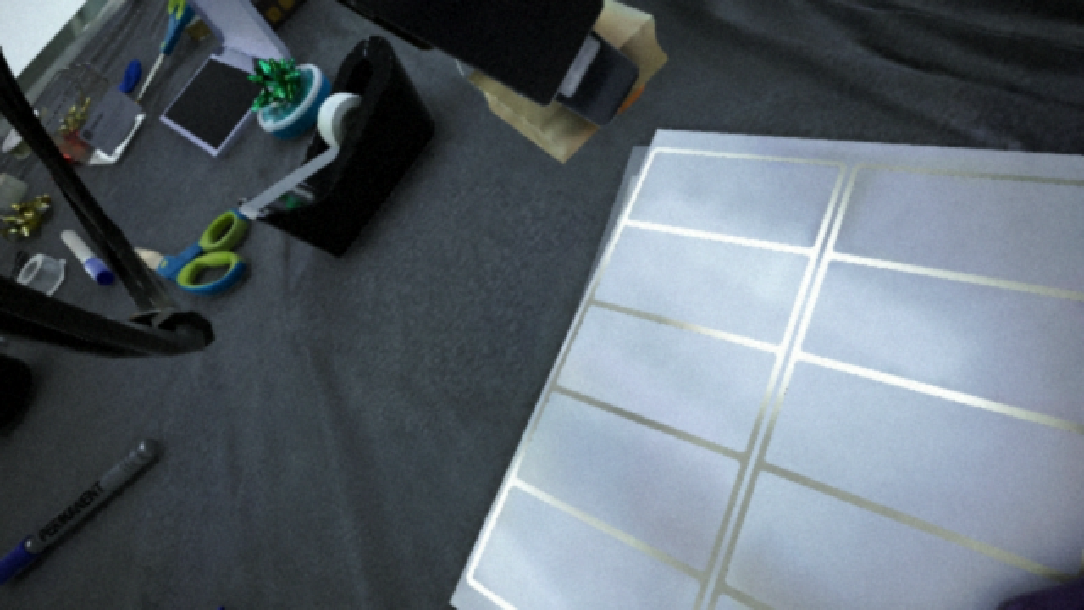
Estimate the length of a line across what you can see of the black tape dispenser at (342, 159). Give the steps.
True size ≈ 14.3 cm
Edge pixels: (287, 235), (408, 71)
Size in the image = sqrt((408 - 287)^2 + (235 - 71)^2) = 204 px
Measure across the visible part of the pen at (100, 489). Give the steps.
True size ≈ 13.0 cm
Edge pixels: (27, 552), (157, 441)
Size in the image = sqrt((157 - 27)^2 + (552 - 441)^2) = 171 px
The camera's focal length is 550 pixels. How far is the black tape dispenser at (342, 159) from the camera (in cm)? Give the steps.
Distance from the camera = focal length * true size / size in the image = 550 * 14.3 / 204 = 38.6 cm
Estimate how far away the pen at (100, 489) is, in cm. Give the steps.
Distance from the camera = focal length * true size / size in the image = 550 * 13.0 / 171 = 41.8 cm
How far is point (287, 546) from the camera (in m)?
0.326
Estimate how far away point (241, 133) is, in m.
0.571
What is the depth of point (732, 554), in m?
0.220
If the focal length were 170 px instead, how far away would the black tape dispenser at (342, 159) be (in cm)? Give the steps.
Distance from the camera = focal length * true size / size in the image = 170 * 14.3 / 204 = 11.9 cm
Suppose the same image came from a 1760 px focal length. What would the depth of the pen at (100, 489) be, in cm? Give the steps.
Distance from the camera = focal length * true size / size in the image = 1760 * 13.0 / 171 = 133.8 cm
